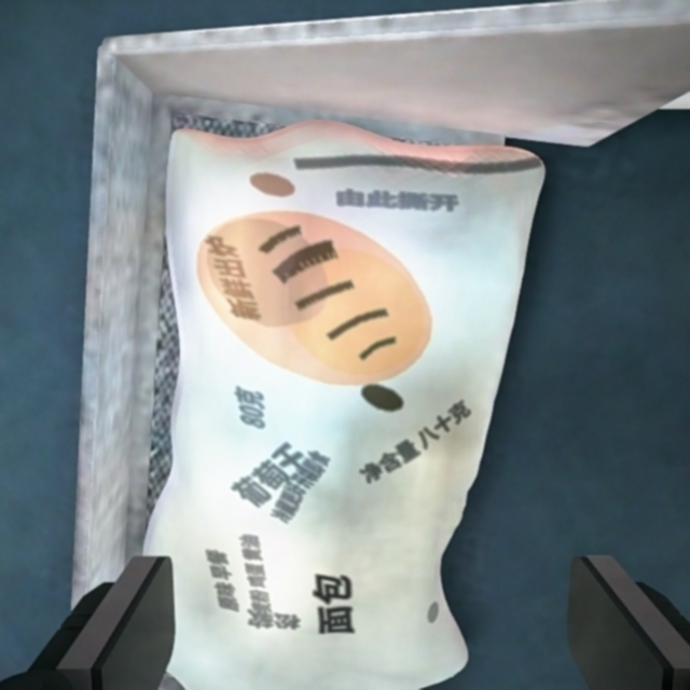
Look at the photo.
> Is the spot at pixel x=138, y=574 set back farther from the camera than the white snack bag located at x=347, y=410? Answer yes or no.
no
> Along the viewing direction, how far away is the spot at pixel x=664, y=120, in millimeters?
177 millimeters
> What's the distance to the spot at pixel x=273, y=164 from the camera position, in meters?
0.166 meters
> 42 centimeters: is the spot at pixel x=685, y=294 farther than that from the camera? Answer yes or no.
no
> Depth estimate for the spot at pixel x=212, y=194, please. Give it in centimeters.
16.8 centimeters
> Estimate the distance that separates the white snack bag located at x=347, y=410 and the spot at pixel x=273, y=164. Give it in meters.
0.067 meters
